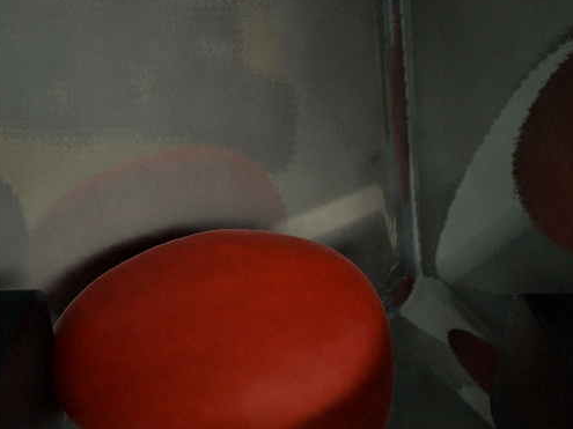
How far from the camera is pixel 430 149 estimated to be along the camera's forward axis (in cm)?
10.4

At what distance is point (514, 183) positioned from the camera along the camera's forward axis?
9.1cm

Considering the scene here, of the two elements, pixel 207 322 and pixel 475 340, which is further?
pixel 475 340

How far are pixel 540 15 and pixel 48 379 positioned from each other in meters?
0.074

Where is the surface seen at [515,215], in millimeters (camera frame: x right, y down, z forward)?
(33, 0, 94)

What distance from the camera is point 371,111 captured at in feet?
0.341

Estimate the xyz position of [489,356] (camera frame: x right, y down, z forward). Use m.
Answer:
(0.035, 0.025, 0.113)

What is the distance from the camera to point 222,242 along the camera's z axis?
0.087 meters

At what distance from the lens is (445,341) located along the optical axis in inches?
4.67

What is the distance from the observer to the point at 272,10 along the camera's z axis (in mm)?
88

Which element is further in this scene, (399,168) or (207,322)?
(399,168)

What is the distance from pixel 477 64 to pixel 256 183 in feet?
0.119

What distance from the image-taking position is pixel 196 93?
0.291 ft

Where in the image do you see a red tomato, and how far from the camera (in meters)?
(130,350), 0.078 meters

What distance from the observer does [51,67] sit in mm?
78

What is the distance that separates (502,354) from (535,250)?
0.055 ft

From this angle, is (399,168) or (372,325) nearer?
(372,325)
